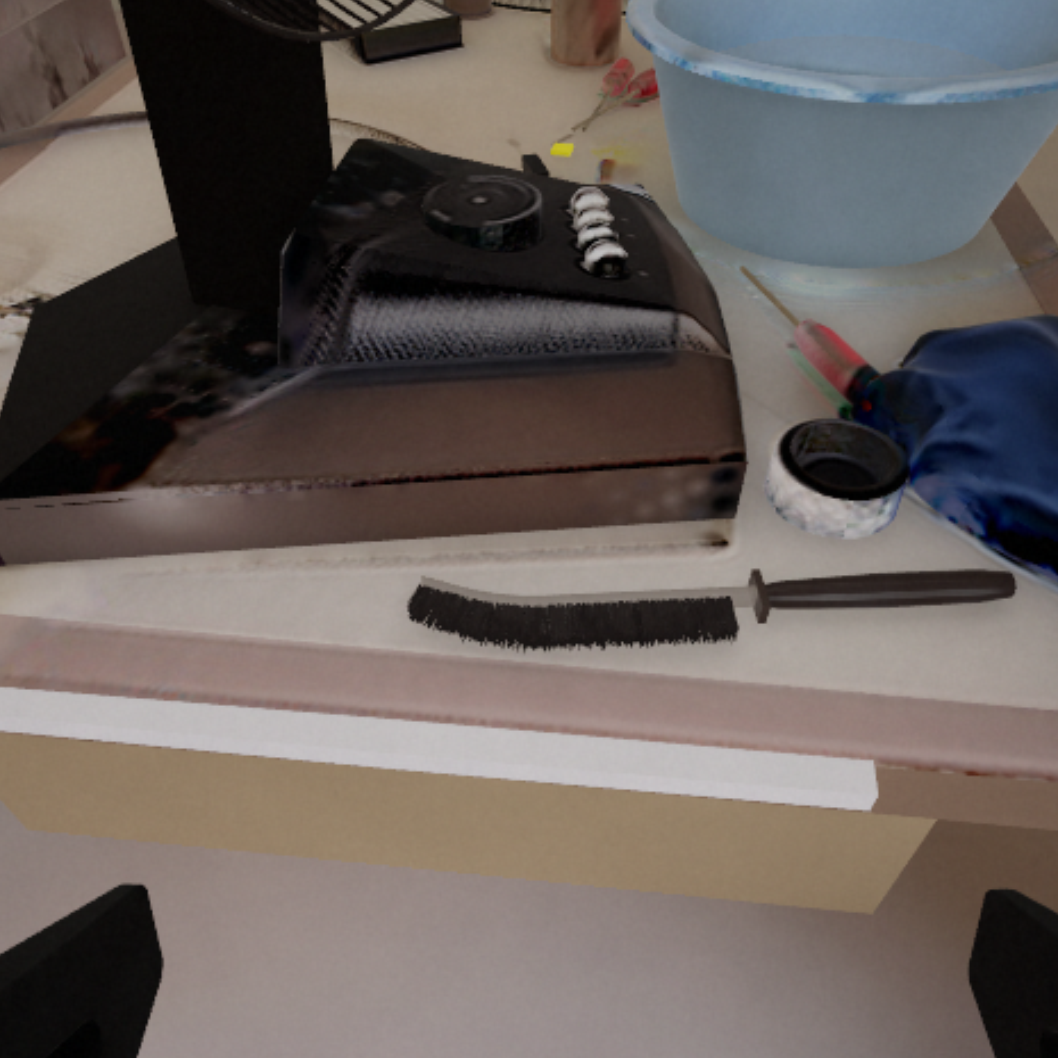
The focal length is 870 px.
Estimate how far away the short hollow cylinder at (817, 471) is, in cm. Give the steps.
True size ≈ 5.4 cm
Edges: (771, 456), (900, 500)
Apparent size = √((900 - 771)² + (500 - 456)²) = 136 px
Depth = focal length × true size / apparent size = 870 × 5.4 / 136 = 34.5 cm
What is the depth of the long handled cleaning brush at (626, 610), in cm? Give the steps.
True size ≈ 20.4 cm
Edges: (407, 615), (957, 604)
Apparent size = √((957 - 407)² + (615 - 604)²) = 550 px
Depth = focal length × true size / apparent size = 870 × 20.4 / 550 = 32.3 cm
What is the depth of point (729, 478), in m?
0.348
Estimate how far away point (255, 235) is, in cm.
38.7
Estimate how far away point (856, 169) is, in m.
0.452
